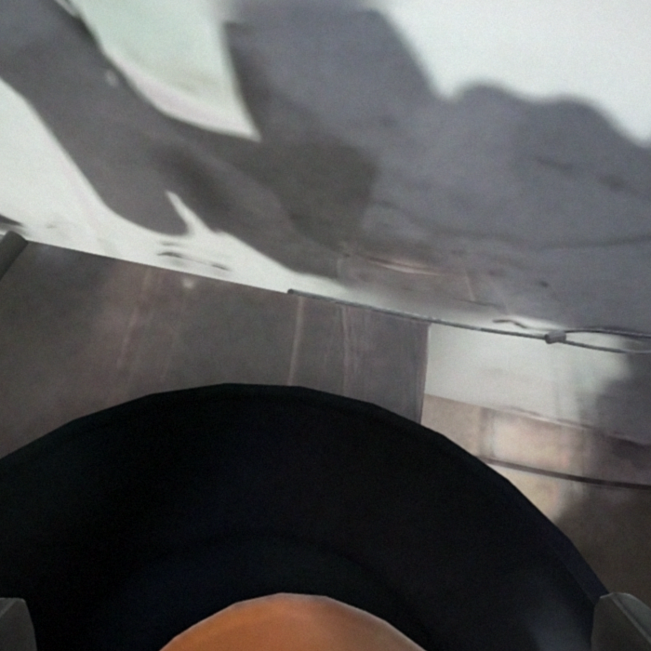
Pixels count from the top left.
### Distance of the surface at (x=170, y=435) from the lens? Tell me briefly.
About 145 mm.

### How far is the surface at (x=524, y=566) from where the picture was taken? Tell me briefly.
About 139 mm.

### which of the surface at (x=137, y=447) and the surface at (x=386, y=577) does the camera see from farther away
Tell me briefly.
The surface at (x=386, y=577), I'd say.

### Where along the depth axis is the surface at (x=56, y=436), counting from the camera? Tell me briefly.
Looks like 136 mm.

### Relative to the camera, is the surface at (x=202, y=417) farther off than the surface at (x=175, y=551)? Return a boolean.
false

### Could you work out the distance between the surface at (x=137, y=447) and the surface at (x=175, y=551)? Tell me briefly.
Close to 42 mm.

